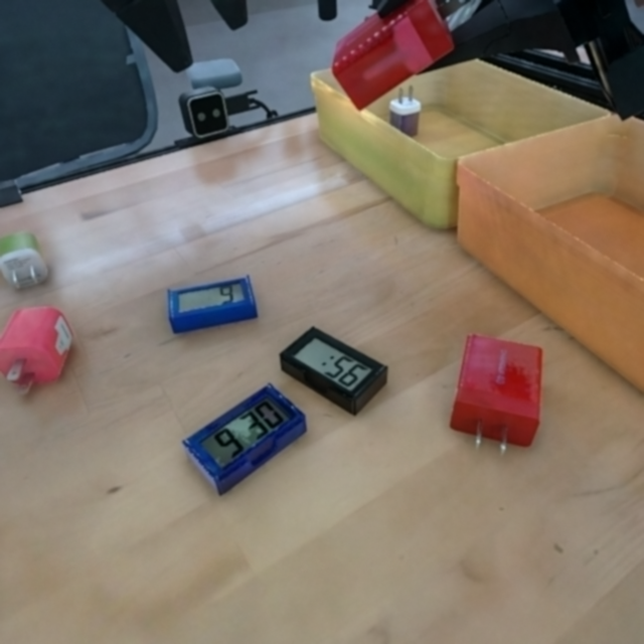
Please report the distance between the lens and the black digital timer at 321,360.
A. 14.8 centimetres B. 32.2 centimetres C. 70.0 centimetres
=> B
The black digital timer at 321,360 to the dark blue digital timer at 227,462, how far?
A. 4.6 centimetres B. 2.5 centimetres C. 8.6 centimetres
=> C
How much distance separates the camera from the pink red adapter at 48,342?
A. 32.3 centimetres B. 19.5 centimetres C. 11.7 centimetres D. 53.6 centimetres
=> A
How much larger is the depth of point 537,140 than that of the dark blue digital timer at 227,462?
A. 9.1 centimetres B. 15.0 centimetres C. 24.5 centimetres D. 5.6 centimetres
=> B
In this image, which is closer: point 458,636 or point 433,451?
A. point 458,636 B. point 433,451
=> A
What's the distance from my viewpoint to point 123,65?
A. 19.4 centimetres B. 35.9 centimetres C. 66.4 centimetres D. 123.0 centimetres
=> D
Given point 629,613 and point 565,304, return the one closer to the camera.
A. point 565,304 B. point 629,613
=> B
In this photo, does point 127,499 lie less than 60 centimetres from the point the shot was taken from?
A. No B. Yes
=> B
